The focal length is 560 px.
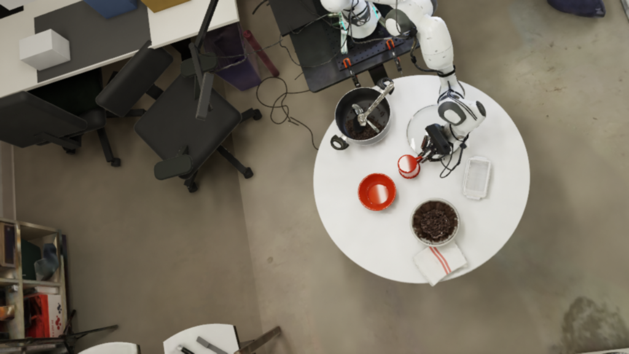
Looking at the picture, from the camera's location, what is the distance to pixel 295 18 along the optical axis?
262.7 centimetres

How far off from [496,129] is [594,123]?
93.6cm

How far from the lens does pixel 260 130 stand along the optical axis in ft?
11.397

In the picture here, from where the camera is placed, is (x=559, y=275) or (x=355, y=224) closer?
(x=355, y=224)

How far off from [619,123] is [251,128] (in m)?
2.055

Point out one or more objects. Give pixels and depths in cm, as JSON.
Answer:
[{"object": "furniture", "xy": [230, 341], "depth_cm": 278.3}, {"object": "white box", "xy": [53, 48], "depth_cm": 292.3}, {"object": "steel bowl", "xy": [444, 204], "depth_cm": 229.6}, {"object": "white towel", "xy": [443, 257], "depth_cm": 227.8}, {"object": "red mug", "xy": [410, 165], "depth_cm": 232.5}, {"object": "black pot", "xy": [365, 99], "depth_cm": 254.4}]

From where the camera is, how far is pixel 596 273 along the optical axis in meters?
2.805

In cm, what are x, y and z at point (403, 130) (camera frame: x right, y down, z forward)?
(39.2, -20.3, 247.2)

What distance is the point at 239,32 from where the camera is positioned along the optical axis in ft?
10.694

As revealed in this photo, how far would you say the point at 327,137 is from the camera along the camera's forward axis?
100.74 inches

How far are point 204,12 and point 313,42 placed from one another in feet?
2.203

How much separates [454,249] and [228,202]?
62.44 inches

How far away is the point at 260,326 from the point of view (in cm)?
319.2

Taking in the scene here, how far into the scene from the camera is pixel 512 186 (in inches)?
90.42

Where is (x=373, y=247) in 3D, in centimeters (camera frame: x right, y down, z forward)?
(24.8, 30.0, 238.8)

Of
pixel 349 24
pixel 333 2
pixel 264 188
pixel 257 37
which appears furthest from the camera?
pixel 257 37

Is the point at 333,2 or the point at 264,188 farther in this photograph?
the point at 264,188

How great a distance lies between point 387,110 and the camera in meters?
2.501
